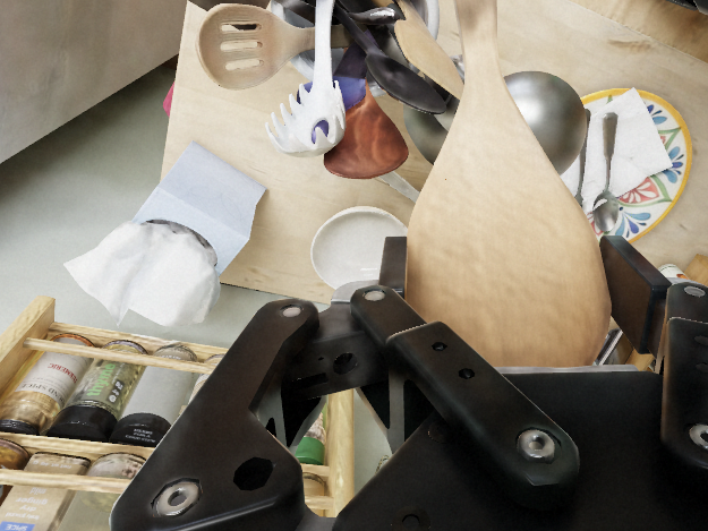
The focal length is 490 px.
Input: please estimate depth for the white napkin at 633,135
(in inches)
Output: about 24.4 inches
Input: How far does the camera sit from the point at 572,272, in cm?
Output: about 14.8 centimeters
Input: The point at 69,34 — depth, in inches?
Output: about 31.6 inches
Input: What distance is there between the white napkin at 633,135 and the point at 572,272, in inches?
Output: about 23.7 inches
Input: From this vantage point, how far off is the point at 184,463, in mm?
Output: about 80 millimeters
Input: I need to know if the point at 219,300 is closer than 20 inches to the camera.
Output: no
